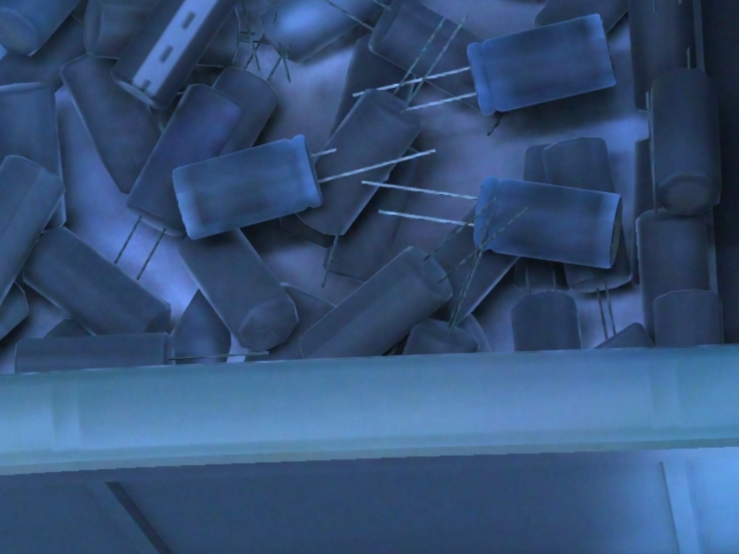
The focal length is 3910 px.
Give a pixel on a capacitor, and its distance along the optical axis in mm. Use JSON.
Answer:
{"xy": [192, 32], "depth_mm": 712}

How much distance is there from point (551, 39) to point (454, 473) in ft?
0.378

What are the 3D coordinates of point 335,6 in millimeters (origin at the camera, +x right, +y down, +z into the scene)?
(-6, -49, 716)

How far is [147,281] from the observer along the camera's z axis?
727 millimetres

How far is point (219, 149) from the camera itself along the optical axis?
0.718 m

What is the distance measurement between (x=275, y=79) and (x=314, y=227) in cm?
3.7

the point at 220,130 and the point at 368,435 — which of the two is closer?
the point at 368,435

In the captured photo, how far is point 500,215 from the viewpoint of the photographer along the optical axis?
69.4 cm

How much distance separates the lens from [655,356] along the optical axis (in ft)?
1.901

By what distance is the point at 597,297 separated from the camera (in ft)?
2.348

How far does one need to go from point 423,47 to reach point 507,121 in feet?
0.079

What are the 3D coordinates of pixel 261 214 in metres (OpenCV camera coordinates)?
(-0.019, -0.011, 0.704)

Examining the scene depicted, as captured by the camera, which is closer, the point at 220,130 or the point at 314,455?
the point at 314,455

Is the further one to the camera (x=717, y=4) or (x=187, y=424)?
(x=717, y=4)

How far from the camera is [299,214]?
28.00 inches

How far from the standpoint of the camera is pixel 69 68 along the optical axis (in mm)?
727

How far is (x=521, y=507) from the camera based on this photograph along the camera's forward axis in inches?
25.13
